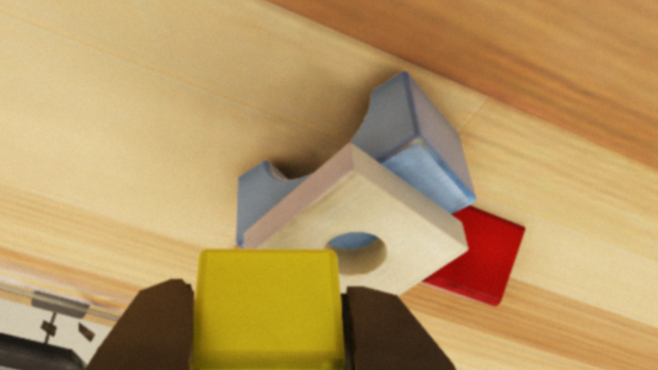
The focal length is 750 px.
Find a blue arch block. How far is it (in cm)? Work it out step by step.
Pixel: (424, 150)
Edges: (370, 101), (469, 172)
Size in pixels = sqrt((469 - 370)**2 + (172 - 101)**2) = 122 px
Real size ~ 3.3 cm
Distance from the camera = focal length * real size / size in pixels = 750 * 3.3 / 122 = 20.3 cm
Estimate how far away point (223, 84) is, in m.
0.206
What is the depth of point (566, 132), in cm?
21.8
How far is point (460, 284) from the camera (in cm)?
24.1
